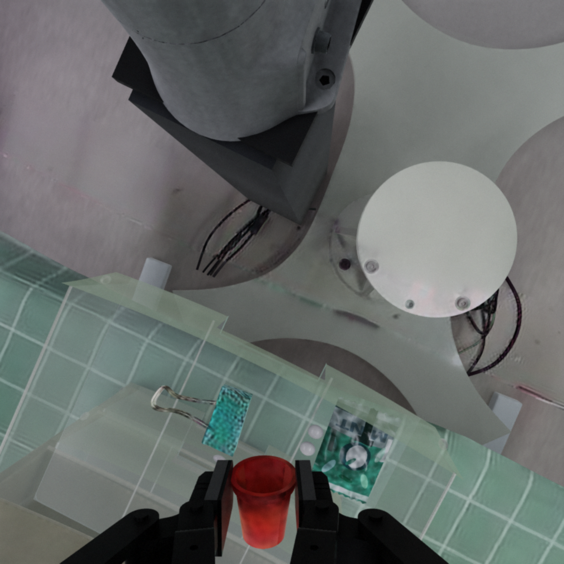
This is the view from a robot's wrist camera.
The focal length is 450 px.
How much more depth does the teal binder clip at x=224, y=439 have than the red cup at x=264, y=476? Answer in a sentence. I'd say 40 millimetres.
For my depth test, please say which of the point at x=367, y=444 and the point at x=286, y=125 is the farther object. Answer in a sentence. I'd go with the point at x=286, y=125.
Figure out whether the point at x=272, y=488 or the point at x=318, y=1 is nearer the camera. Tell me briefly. Looks like the point at x=272, y=488.
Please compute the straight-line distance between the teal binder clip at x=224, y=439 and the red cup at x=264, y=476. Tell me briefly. 47 millimetres or so.
